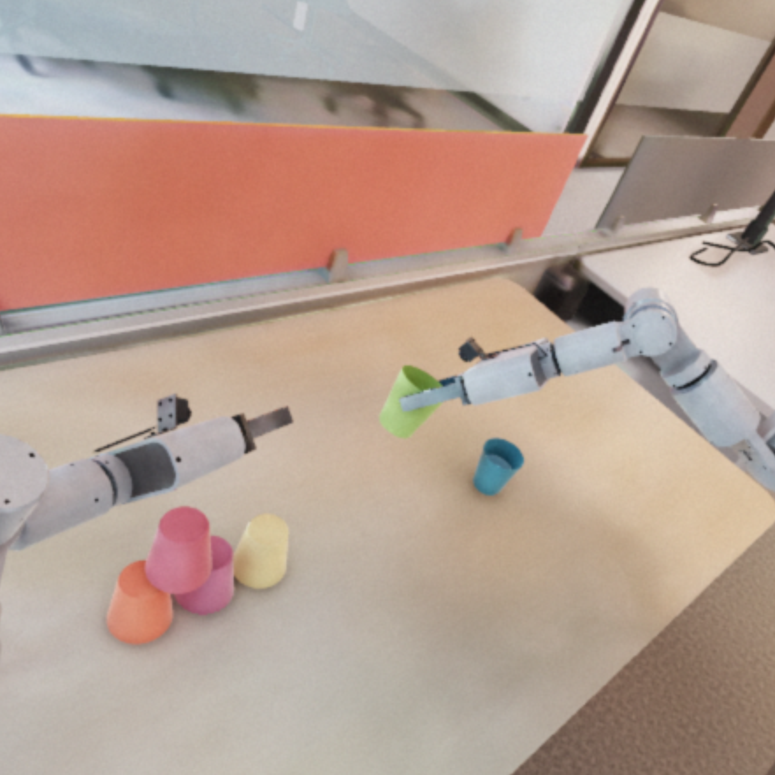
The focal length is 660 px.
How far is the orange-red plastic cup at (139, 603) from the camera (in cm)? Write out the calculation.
Actual size ≈ 10.0 cm
Edges: (139, 561), (139, 642)
Size in pixels = 642 - 561 = 81 px
Depth = focal length × actual size / size in pixels = 660 × 10.0 / 81 = 81.5 cm
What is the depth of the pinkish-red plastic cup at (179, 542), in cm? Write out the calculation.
Actual size ≈ 10.1 cm
Edges: (179, 508), (179, 593)
Size in pixels = 593 - 508 = 85 px
Depth = focal length × actual size / size in pixels = 660 × 10.1 / 85 = 78.4 cm
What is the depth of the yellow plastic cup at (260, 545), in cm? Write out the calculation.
Actual size ≈ 10.2 cm
Edges: (260, 515), (260, 588)
Size in pixels = 588 - 515 = 73 px
Depth = focal length × actual size / size in pixels = 660 × 10.2 / 73 = 92.2 cm
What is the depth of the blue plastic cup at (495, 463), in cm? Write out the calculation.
Actual size ≈ 10.2 cm
Edges: (476, 486), (513, 442)
Size in pixels = √((513 - 476)² + (486 - 442)²) = 57 px
Depth = focal length × actual size / size in pixels = 660 × 10.2 / 57 = 118.1 cm
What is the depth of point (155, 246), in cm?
112.7
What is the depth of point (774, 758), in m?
1.850
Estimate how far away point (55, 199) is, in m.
0.967
